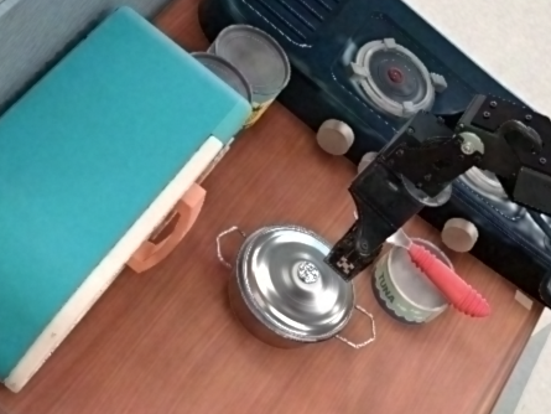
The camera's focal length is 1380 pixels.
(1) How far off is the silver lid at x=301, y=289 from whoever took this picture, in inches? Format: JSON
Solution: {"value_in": 39.8}
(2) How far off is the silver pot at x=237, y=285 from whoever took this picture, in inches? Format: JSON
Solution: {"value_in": 40.1}
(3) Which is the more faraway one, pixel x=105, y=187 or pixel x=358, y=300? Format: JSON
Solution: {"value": "pixel x=358, y=300"}
